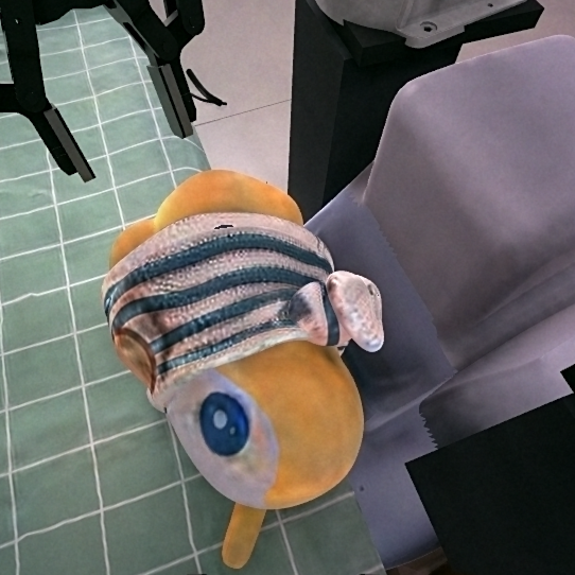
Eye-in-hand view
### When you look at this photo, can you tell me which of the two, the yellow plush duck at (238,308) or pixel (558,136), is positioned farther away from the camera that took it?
Pixel (558,136).

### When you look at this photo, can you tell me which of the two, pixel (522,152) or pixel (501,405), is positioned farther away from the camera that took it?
Pixel (501,405).

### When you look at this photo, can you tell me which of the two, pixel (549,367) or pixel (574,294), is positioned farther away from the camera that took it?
Pixel (549,367).

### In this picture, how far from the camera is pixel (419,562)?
753 millimetres.

